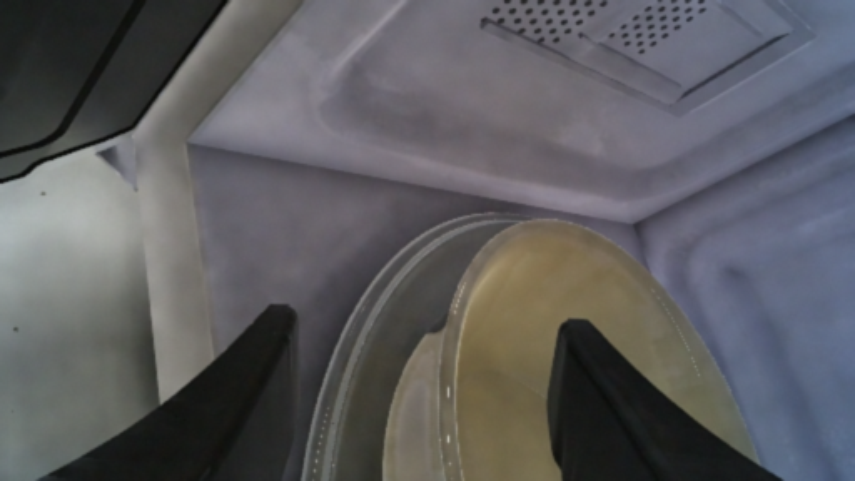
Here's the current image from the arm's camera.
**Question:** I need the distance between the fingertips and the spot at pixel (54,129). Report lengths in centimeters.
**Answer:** 10.9

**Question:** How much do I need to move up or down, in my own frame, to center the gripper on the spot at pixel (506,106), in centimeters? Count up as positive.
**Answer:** +1.5

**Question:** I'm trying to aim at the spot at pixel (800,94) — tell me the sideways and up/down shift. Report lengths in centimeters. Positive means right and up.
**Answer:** +15.3, +0.7

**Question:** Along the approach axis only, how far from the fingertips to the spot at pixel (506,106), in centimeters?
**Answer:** 11.8

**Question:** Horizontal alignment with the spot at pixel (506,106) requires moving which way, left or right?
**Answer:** right

